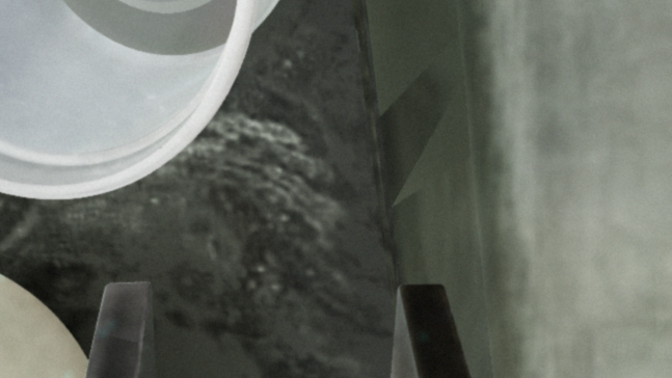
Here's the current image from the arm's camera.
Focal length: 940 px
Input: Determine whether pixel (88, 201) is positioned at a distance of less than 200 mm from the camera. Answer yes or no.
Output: No
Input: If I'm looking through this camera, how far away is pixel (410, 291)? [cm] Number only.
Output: 14.6
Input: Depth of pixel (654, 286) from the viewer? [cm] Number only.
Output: 41.8
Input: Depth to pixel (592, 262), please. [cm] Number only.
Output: 41.9
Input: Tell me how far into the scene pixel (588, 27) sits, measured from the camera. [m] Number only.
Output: 0.383
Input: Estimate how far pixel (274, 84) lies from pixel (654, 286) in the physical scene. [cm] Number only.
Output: 22.4
